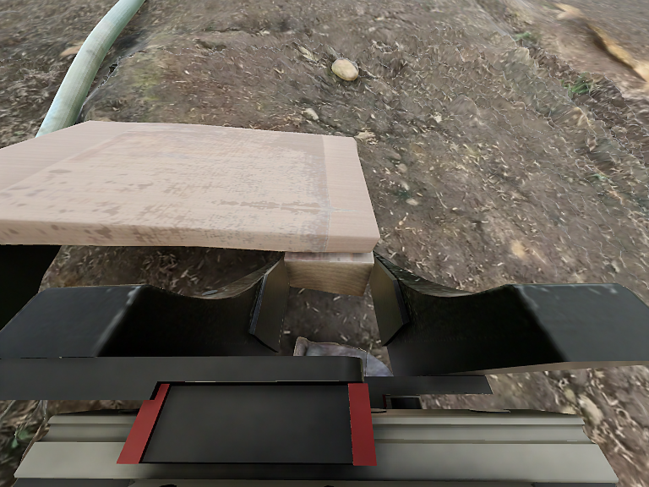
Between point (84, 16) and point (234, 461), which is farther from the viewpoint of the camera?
point (84, 16)

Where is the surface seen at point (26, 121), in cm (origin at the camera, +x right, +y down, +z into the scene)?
(-51.7, -21.2, 32.8)

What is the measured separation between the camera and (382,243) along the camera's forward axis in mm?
240

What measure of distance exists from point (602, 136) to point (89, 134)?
797 millimetres

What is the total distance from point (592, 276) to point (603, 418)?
164 millimetres

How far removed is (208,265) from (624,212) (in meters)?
0.610

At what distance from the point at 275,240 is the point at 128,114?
361mm

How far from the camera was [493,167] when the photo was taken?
12.27 inches

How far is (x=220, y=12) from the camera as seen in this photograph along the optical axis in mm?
431

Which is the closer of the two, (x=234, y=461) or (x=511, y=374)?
(x=234, y=461)

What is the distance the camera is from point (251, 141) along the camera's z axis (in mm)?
199

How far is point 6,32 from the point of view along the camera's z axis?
1.358ft

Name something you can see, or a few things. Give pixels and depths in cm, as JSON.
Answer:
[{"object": "pale stone", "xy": [346, 72], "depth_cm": 36.4}, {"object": "pale green hose", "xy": [110, 29], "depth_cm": 35.9}]

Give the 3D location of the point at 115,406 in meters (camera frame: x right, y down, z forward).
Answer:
(-0.180, 0.140, 0.162)

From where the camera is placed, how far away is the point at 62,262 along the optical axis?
0.224 meters

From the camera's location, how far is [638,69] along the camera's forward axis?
531 mm

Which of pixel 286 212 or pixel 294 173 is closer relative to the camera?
pixel 286 212

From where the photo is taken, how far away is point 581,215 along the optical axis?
288 millimetres
